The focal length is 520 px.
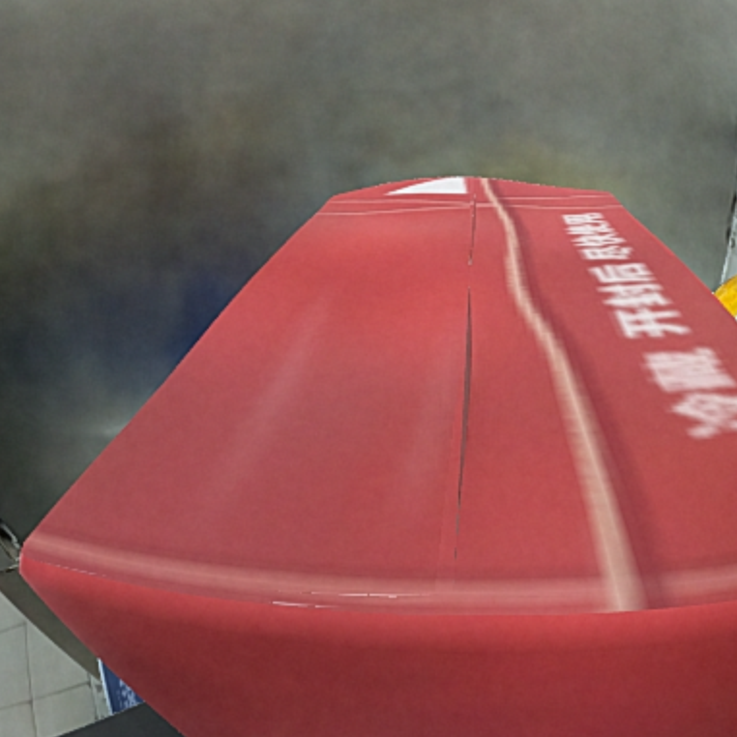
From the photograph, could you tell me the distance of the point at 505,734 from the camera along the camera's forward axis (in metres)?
0.026

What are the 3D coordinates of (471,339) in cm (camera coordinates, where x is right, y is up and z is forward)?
(1.0, 0.3, 5.1)

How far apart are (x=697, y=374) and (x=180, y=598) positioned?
0.043 metres

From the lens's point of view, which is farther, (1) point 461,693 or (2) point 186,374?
(2) point 186,374

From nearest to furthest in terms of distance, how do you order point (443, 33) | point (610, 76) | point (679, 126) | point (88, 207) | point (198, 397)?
point (198, 397) → point (88, 207) → point (443, 33) → point (610, 76) → point (679, 126)

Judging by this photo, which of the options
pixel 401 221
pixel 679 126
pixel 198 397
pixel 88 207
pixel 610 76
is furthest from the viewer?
pixel 679 126

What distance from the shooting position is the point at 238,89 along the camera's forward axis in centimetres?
23.9

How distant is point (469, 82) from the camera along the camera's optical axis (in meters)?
0.287

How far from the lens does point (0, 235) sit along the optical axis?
0.220 metres

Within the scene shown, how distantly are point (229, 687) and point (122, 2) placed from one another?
27.7cm

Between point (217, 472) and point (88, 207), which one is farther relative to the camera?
point (88, 207)

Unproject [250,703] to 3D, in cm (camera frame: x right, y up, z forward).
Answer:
(-0.9, -2.2, 3.0)

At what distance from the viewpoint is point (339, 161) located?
28.3 cm

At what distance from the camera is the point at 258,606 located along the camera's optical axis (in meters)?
0.024

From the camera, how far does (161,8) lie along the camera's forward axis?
0.658ft

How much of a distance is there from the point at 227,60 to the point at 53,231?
0.405 ft

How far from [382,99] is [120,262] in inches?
6.72

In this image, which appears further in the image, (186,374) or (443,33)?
(443,33)

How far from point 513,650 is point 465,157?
1.092ft

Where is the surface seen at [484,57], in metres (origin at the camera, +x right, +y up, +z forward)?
(0.066, 0.196, 0.281)

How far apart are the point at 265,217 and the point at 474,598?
28.3 centimetres

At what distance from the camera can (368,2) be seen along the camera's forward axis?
23.9cm

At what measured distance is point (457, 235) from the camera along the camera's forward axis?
0.079m
